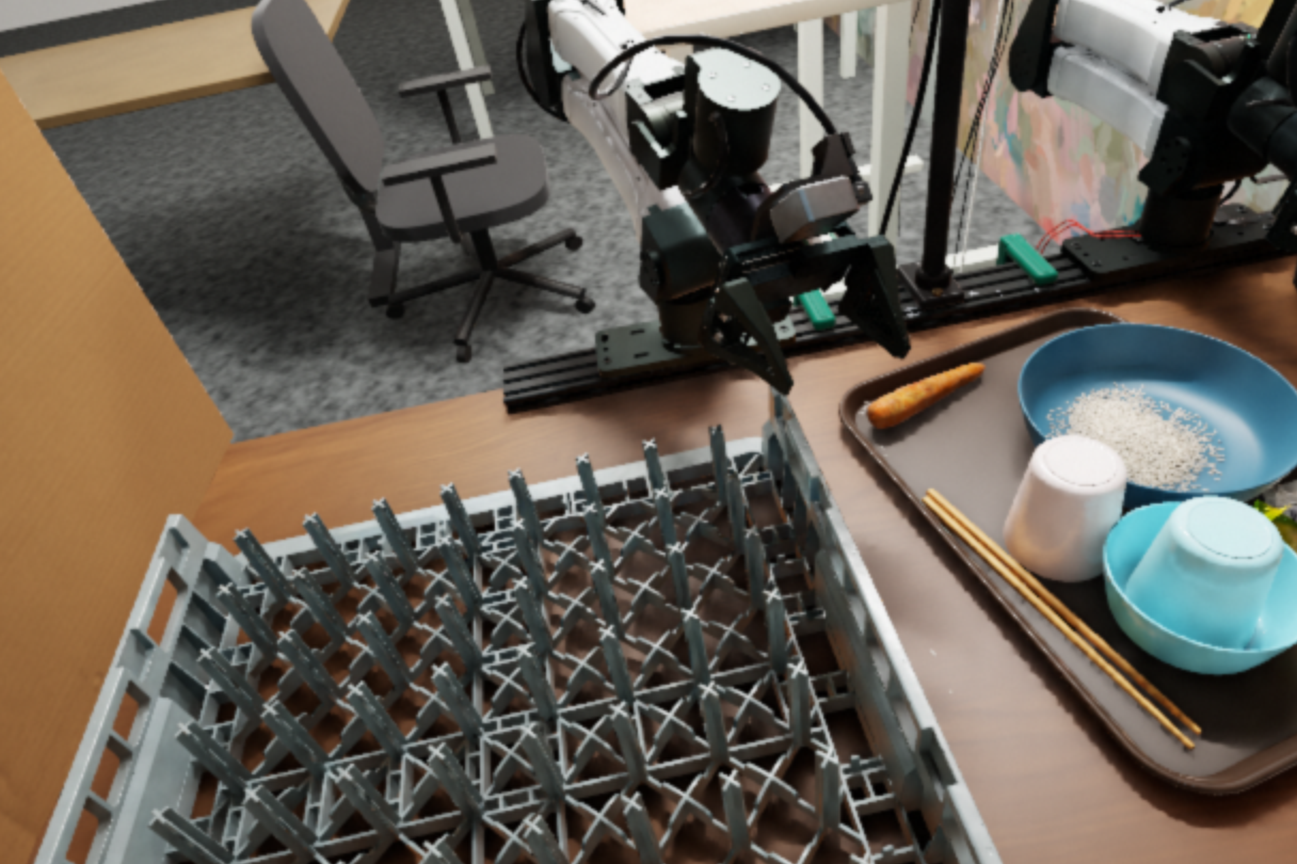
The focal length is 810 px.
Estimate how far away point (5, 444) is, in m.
0.572
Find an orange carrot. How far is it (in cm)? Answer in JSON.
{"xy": [888, 406], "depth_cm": 71.0}
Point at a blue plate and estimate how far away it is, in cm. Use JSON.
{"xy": [1182, 374], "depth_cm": 70.6}
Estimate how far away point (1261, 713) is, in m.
0.501
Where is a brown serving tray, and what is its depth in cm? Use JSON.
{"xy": [1272, 707], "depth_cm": 50.3}
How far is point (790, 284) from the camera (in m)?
0.577
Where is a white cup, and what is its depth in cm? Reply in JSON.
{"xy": [1067, 542], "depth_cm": 56.7}
